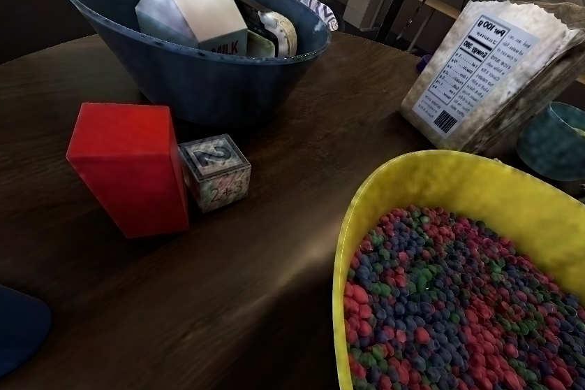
The 3D distance between the small multicoloured pellets at pixel x=435, y=221 and the red block at pixel x=112, y=147 comes to 154 mm.
Looking through the camera, the red block at pixel x=112, y=147 is about 79 mm away.
The physical length of the red block at pixel x=112, y=147 comes to roughly 64 mm.
